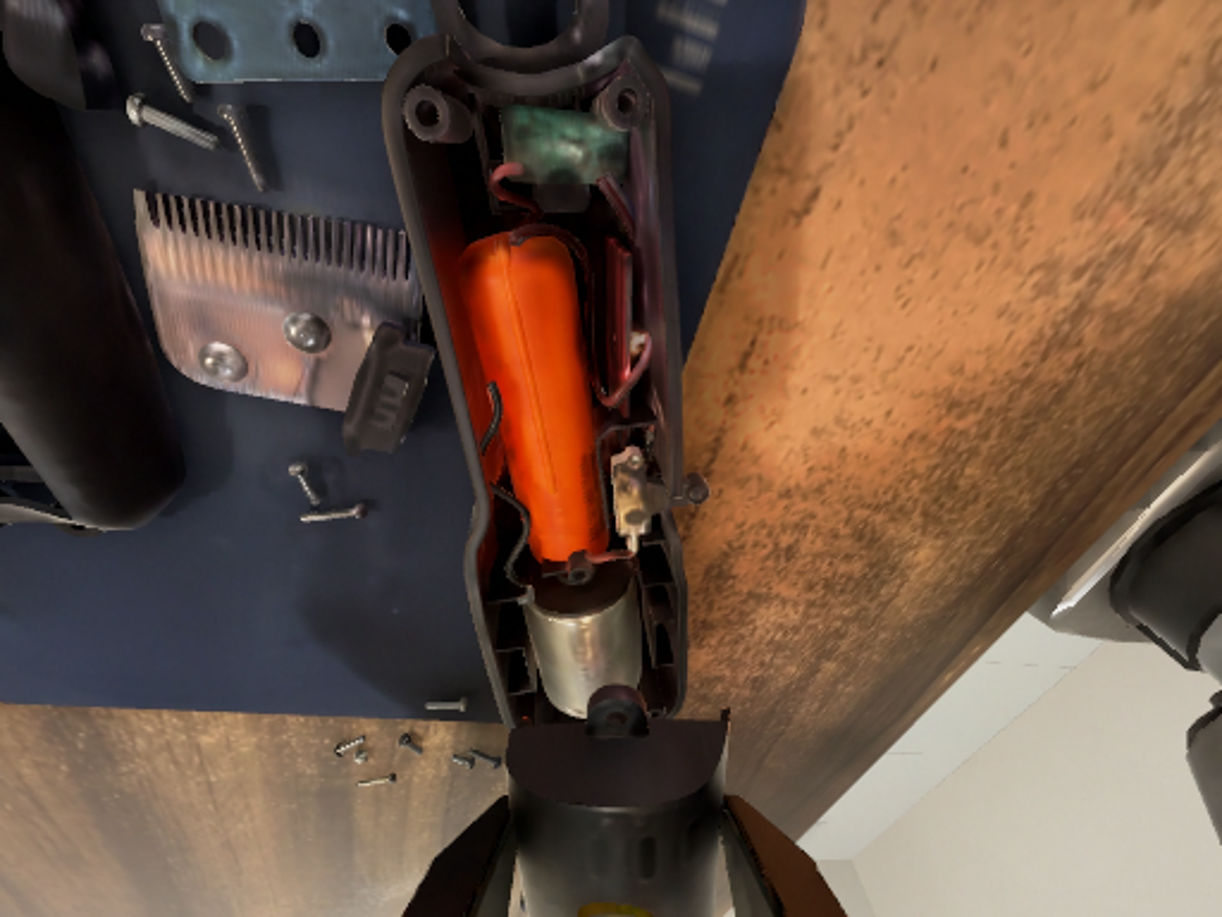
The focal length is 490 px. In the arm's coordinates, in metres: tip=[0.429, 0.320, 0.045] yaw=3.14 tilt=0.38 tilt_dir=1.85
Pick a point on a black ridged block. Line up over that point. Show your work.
Black ridged block: pixel (404, 378)
Where the gripper would land: (603, 652)
Offset right in the picture ≈ -0.036 m
Offset up in the picture ≈ 0.059 m
Picture right, in the arm's axes = (cos(yaw), sin(yaw)) = (cos(3.14), sin(3.14)) = (-1.000, 0.002)
Picture up, in the arm's axes = (-sin(yaw), cos(yaw)) = (-0.002, -1.000)
Move = offset right × picture right + offset up × picture up = -0.036 × (-1.000, 0.002) + 0.059 × (-0.002, -1.000) = (0.036, -0.059) m
Target = tip + move = (0.429, 0.320) + (0.036, -0.059) = (0.465, 0.261) m
Length of the move = √(0.036² + (-0.059)²) = 0.069 m
Lined up already (within 0.02 m)? 0.069 ≥ 0.02, so no
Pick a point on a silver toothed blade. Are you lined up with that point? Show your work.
Silver toothed blade: pixel (206, 304)
Where the gripper would land: (603, 652)
Offset right in the picture ≈ -0.070 m
Offset up in the picture ≈ 0.072 m
Picture right, in the arm's axes = (cos(yaw), sin(yaw)) = (cos(3.14), sin(3.14)) = (-1.000, 0.002)
Picture up, in the arm's axes = (-sin(yaw), cos(yaw)) = (-0.002, -1.000)
Move = offset right × picture right + offset up × picture up = -0.070 × (-1.000, 0.002) + 0.072 × (-0.002, -1.000) = (0.070, -0.072) m
Target = tip + move = (0.429, 0.320) + (0.070, -0.072) = (0.499, 0.248) m
Length of the move = √(0.070² + (-0.072)²) = 0.100 m
Lined up (within 0.02 m)? 0.100 ≥ 0.02, so no
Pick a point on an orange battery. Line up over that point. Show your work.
Orange battery: pixel (519, 323)
Where the gripper would land: (603, 652)
Offset right in the picture ≈ -0.012 m
Offset up in the picture ≈ 0.074 m
Picture right, in the arm's axes = (cos(yaw), sin(yaw)) = (cos(3.14), sin(3.14)) = (-1.000, 0.002)
Picture up, in the arm's axes = (-sin(yaw), cos(yaw)) = (-0.002, -1.000)
Move = offset right × picture right + offset up × picture up = -0.012 × (-1.000, 0.002) + 0.074 × (-0.002, -1.000) = (0.012, -0.074) m
Target = tip + move = (0.429, 0.320) + (0.012, -0.074) = (0.441, 0.246) m
Length of the move = √(0.012² + (-0.074)²) = 0.075 m
Lined up already (within 0.02 m)? 0.075 ≥ 0.02, so no
